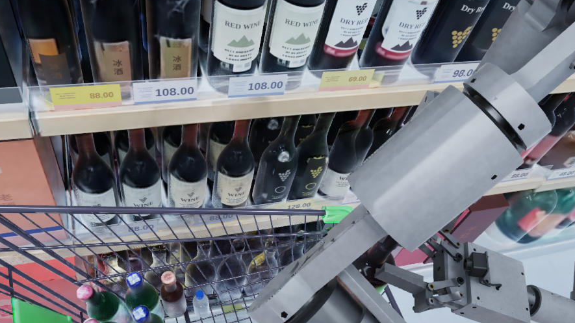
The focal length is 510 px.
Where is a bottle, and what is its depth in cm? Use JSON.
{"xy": [405, 7], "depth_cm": 75.8}
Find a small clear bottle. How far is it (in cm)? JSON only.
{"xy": [199, 303], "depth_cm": 106.0}
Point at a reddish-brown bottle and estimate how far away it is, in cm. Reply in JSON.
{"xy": [174, 307], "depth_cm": 105.5}
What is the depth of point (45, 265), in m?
0.906
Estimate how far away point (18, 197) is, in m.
0.881
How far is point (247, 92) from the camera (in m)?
0.801
